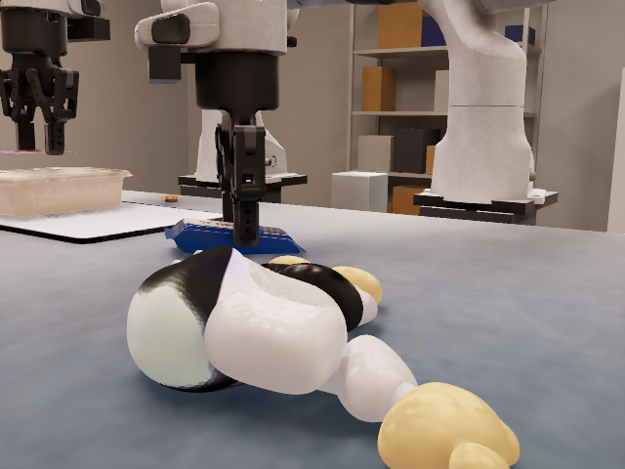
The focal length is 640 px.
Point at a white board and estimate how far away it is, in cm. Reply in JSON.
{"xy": [76, 225], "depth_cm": 69.4}
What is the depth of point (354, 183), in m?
1.17
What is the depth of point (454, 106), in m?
0.95
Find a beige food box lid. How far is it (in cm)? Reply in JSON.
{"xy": [62, 171], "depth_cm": 84.3}
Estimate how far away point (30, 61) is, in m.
0.78
